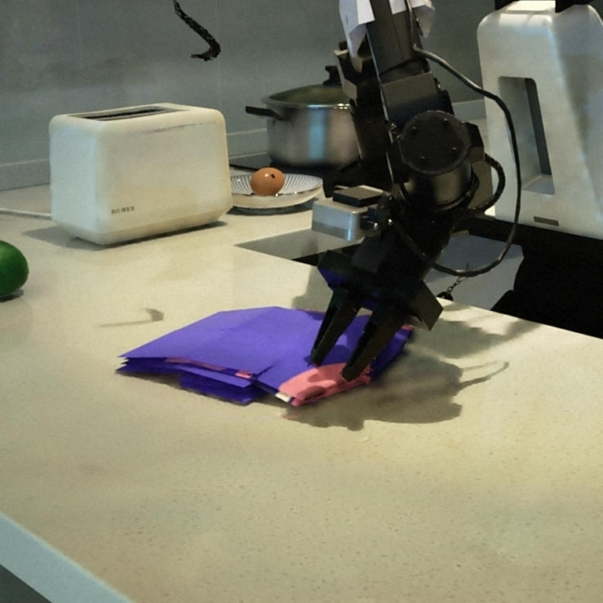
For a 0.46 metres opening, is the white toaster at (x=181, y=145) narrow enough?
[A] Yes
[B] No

A

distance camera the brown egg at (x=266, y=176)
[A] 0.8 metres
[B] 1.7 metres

B

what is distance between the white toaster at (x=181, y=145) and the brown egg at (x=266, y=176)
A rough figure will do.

0.2 metres

